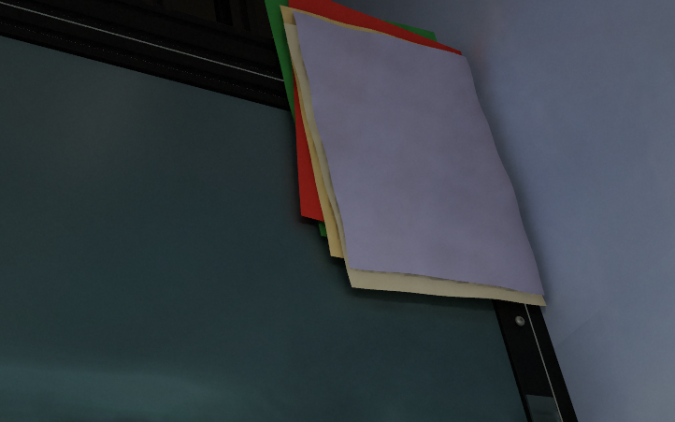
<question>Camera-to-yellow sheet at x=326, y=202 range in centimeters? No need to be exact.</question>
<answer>93</answer>
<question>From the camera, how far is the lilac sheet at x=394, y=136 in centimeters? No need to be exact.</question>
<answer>102</answer>
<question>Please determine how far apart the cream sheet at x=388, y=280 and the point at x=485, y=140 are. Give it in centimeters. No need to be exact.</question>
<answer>25</answer>
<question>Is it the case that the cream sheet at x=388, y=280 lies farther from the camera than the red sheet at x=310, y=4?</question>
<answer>No</answer>
